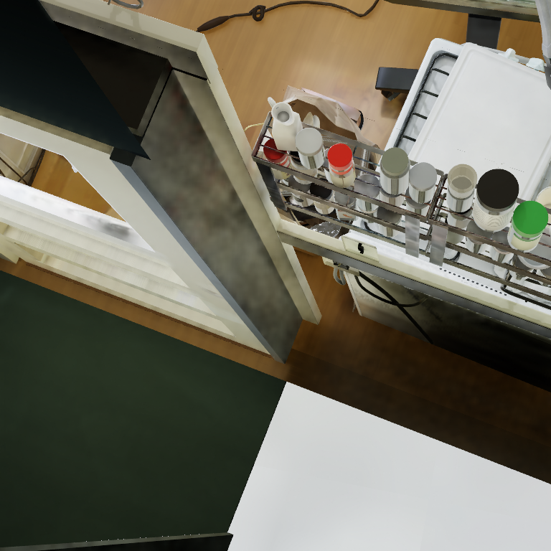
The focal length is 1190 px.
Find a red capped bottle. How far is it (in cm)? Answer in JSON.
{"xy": [342, 164], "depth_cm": 186.6}
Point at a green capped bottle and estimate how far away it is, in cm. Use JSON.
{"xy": [528, 224], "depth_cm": 179.6}
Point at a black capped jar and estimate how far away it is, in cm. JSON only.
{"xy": [498, 182], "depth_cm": 179.9}
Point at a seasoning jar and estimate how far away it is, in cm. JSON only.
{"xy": [308, 155], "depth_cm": 190.5}
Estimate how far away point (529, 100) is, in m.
2.683
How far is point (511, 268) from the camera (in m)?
2.037
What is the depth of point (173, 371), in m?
3.691
